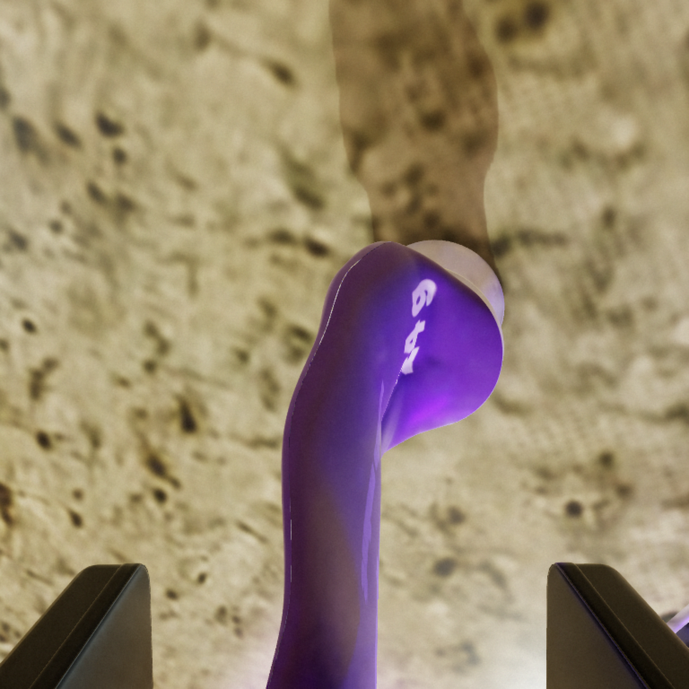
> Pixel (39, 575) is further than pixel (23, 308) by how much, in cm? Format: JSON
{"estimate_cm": 4.0}
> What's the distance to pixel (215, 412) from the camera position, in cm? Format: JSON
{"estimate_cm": 17.6}
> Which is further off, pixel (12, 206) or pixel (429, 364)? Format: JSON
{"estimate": "pixel (12, 206)"}
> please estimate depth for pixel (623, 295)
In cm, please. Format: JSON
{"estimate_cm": 13.7}
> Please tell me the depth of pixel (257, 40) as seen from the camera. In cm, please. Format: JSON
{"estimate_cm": 13.8}
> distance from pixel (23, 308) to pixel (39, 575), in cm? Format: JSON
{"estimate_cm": 9.8}
